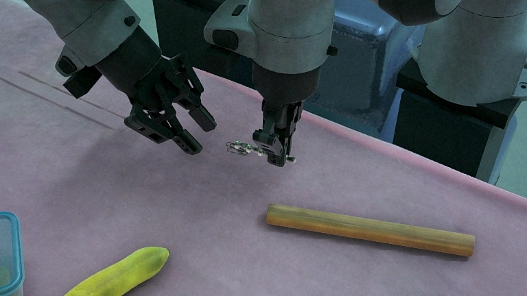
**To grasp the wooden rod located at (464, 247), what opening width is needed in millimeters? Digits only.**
25

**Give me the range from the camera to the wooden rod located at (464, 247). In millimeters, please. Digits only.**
767

